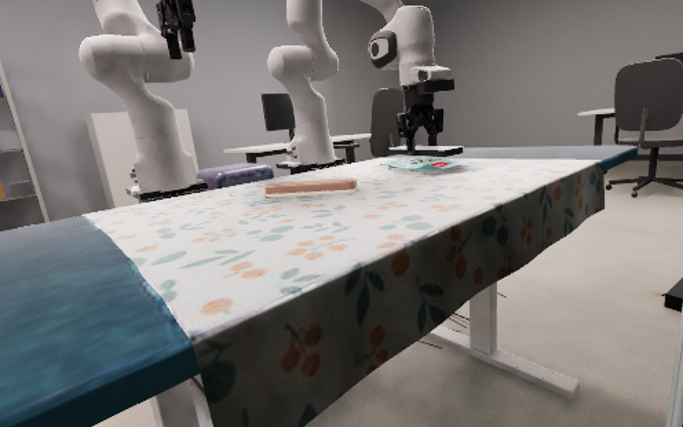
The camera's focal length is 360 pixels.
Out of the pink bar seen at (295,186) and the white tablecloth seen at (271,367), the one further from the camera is the pink bar.
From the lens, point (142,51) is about 89.0 centimeters away.
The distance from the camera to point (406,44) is 86.0 centimeters.
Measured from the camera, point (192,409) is 57.7 centimeters away.
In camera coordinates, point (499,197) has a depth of 55.8 centimeters.
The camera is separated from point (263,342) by 28.3 centimeters.
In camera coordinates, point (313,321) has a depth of 31.4 centimeters.
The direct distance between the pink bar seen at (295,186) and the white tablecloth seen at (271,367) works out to 48.2 centimeters.
